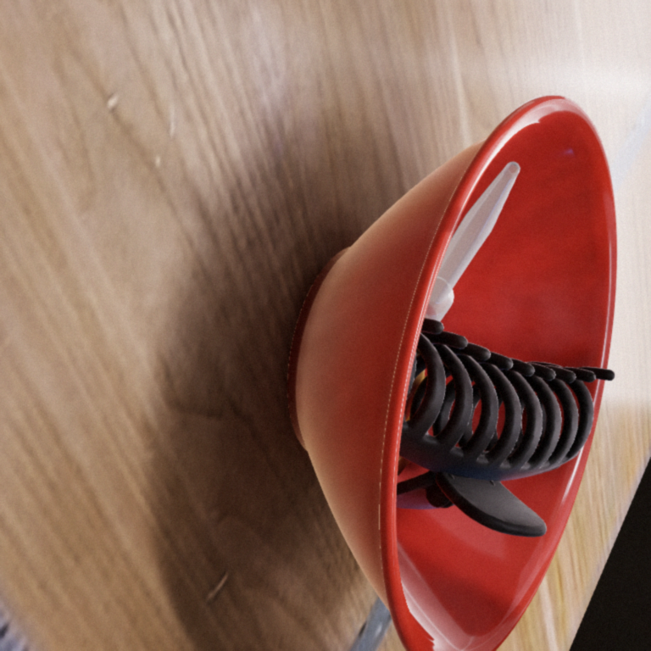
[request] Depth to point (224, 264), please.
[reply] 344 mm
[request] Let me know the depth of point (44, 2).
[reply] 269 mm
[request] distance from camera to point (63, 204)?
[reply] 285 mm
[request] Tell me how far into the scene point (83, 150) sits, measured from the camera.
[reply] 288 mm
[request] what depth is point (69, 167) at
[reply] 284 mm
